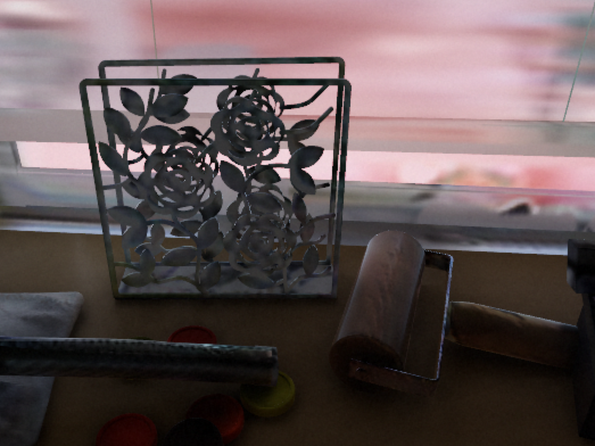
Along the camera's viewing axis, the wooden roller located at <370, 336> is 32 centimeters out.
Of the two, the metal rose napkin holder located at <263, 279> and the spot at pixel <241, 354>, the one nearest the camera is the spot at pixel <241, 354>.
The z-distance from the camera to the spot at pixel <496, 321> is 36 centimeters.
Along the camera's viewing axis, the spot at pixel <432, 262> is 42 centimeters out.
